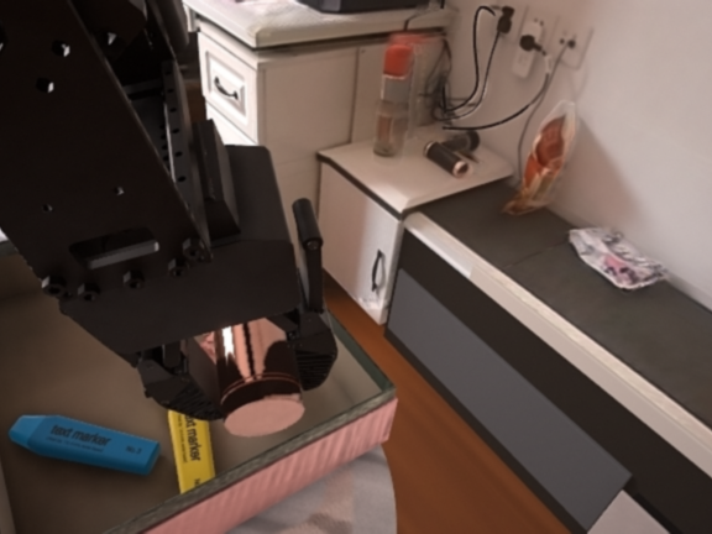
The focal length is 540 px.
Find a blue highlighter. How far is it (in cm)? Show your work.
Position in the image: (47, 439)
Opposite edges: (33, 432), (158, 457)
Apparent span = sqrt((158 - 33)**2 + (457 - 432)**2) = 127 px
True span ~ 8.4 cm
Depth = focal length * true span / apparent span = 540 * 8.4 / 127 = 35.7 cm
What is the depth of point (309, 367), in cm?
28.3
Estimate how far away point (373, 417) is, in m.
0.364
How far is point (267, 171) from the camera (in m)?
0.206
